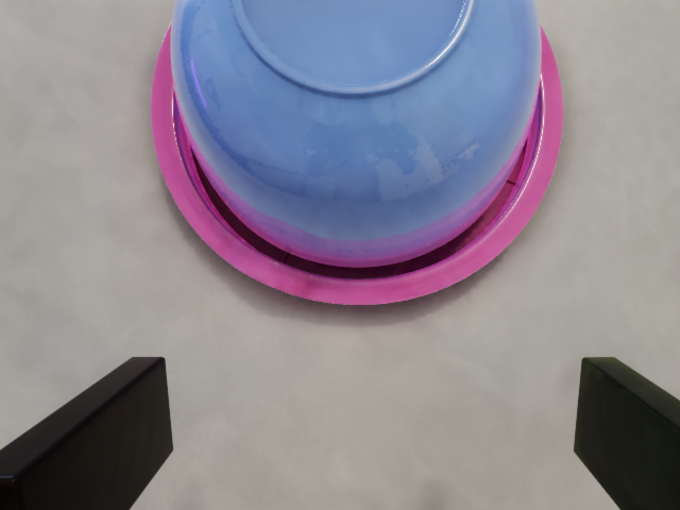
I'd like to know which is nearer the camera: the point at (486,137) or the point at (200,462).
The point at (486,137) is the nearer one.
camera distance: the point at (184,461) less than the point at (389,205)?
no
Estimate how far from the lens the point at (90,353) is.
Roughly 185 millimeters from the viewpoint.
